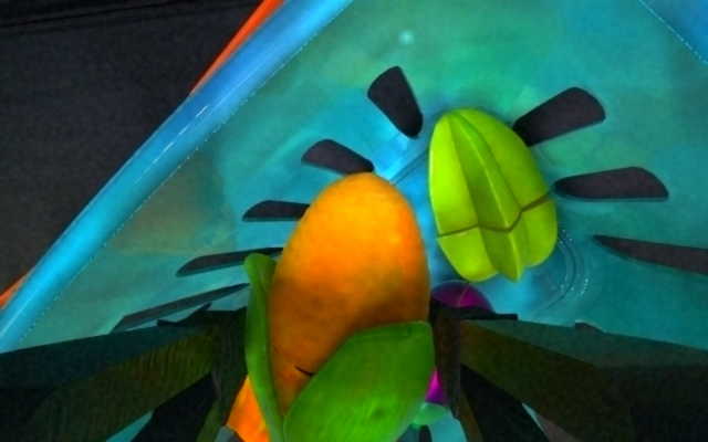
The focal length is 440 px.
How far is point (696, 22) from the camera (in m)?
0.08
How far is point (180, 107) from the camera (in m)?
0.10
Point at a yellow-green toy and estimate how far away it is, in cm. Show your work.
Location: (482, 172)
Edges: (481, 111), (491, 226)
Apparent size = √((491 − 481)² + (226 − 111)²) = 115 px
Actual size ≈ 4.6 cm
Distance from the camera = focal length × actual size / apparent size = 440 × 4.6 / 115 = 17.6 cm
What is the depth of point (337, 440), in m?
0.09
